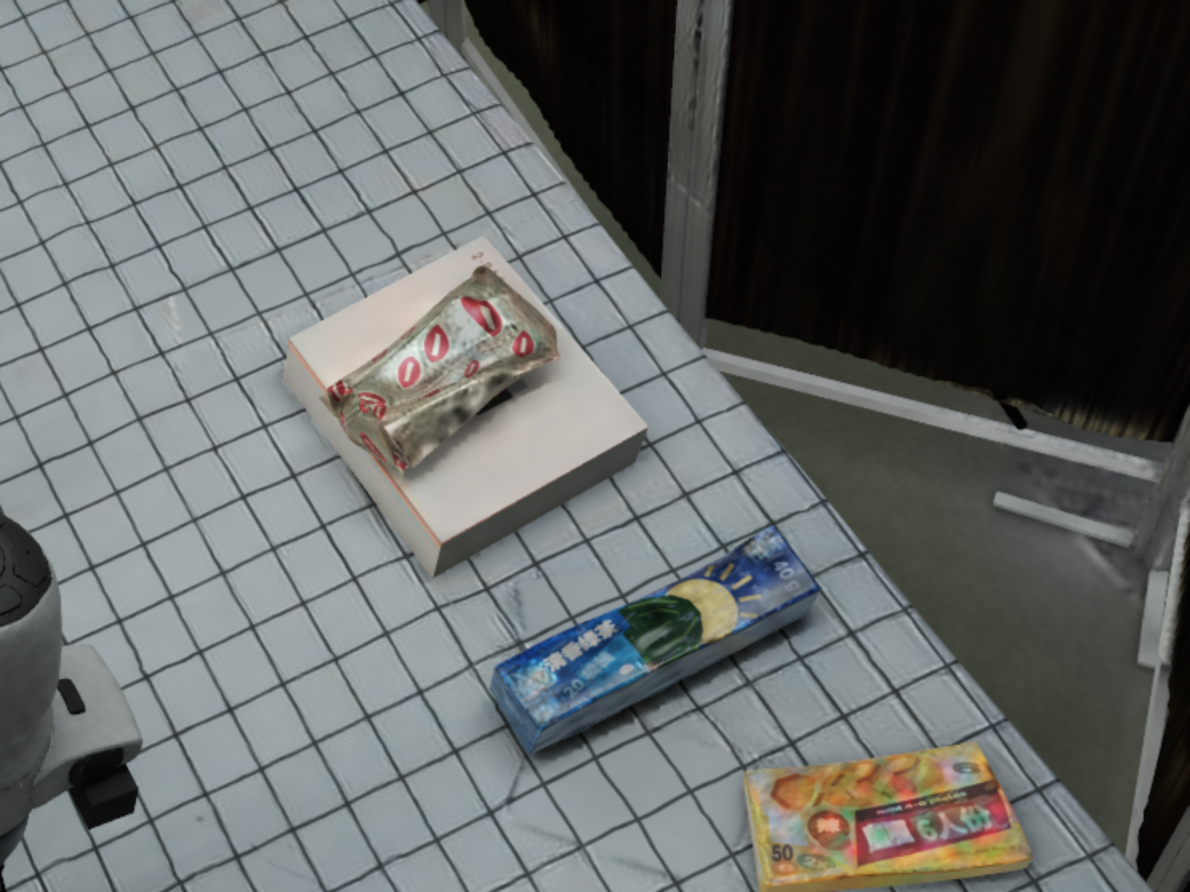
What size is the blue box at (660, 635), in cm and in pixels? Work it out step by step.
Real span ~ 21.3 cm
Edges: (504, 714), (803, 564)
Span in pixels = sqrt((803 - 504)**2 + (714 - 564)**2) = 335 px
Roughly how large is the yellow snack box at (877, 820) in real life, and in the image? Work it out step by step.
Real span ~ 15.8 cm
Edges: (751, 837), (1010, 804)
Span in pixels = sqrt((1010 - 751)**2 + (837 - 804)**2) = 261 px
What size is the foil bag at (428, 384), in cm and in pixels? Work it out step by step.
Real span ~ 15.6 cm
Edges: (355, 444), (530, 303)
Span in pixels = sqrt((530 - 355)**2 + (444 - 303)**2) = 225 px
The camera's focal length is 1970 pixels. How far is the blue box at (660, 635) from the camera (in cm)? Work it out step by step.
Depth = focal length * real span / span in pixels = 1970 * 21.3 / 335 = 125.3 cm
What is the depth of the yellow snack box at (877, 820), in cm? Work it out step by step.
Depth = focal length * real span / span in pixels = 1970 * 15.8 / 261 = 119.3 cm
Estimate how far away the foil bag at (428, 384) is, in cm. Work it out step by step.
Depth = focal length * real span / span in pixels = 1970 * 15.6 / 225 = 136.6 cm
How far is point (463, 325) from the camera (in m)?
1.339
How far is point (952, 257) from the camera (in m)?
1.851
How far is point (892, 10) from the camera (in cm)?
163.2
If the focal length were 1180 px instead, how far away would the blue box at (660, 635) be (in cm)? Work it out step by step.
Depth = focal length * real span / span in pixels = 1180 * 21.3 / 335 = 75.0 cm
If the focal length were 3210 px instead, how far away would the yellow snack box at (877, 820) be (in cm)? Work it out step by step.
Depth = focal length * real span / span in pixels = 3210 * 15.8 / 261 = 194.3 cm
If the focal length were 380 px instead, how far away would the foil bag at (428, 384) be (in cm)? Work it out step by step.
Depth = focal length * real span / span in pixels = 380 * 15.6 / 225 = 26.3 cm
